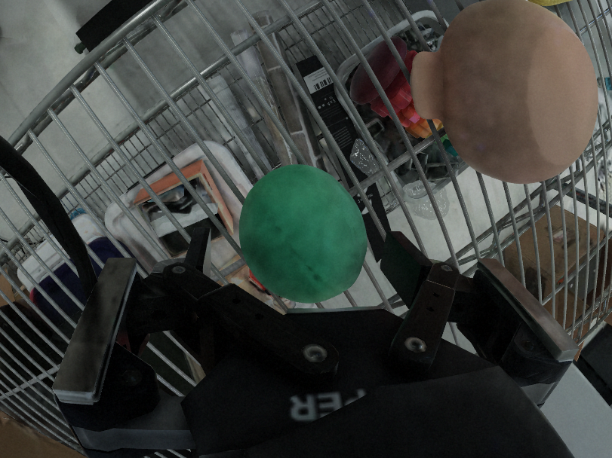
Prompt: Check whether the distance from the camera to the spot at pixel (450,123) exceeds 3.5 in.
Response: yes

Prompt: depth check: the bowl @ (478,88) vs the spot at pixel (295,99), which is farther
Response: the spot at pixel (295,99)

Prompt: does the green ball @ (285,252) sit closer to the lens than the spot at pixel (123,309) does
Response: no

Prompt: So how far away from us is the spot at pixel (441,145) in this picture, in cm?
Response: ~19.4 cm

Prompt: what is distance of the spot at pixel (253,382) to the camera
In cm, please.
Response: ~7.0 cm

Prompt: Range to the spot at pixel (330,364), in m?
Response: ~0.069 m

